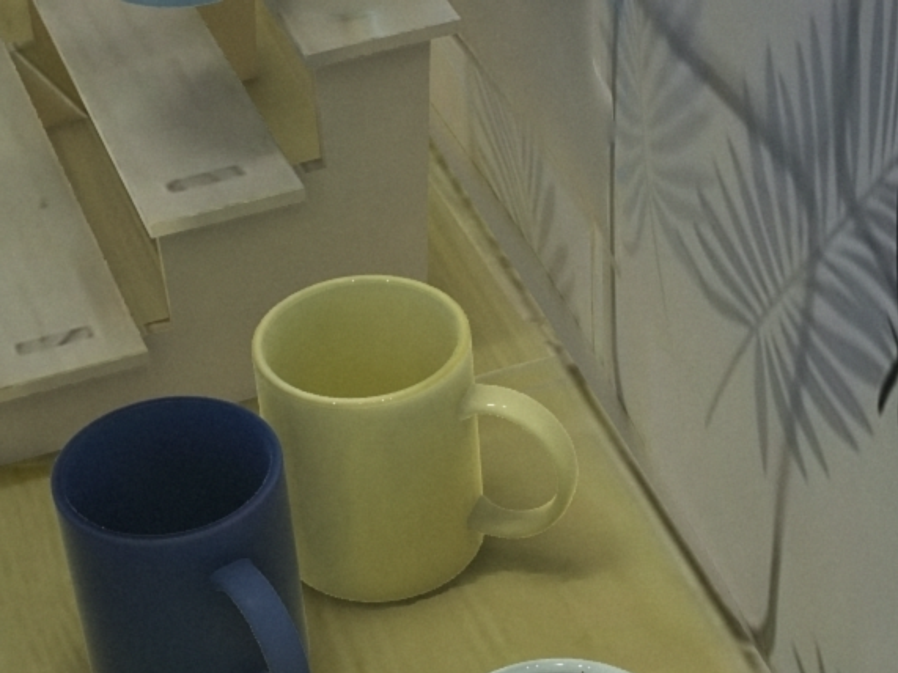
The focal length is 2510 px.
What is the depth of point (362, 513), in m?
0.915
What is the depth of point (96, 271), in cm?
103.5
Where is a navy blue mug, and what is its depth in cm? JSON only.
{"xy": [176, 538], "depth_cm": 83.3}
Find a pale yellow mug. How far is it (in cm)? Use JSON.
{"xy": [354, 444], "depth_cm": 89.5}
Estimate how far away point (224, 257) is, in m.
1.001
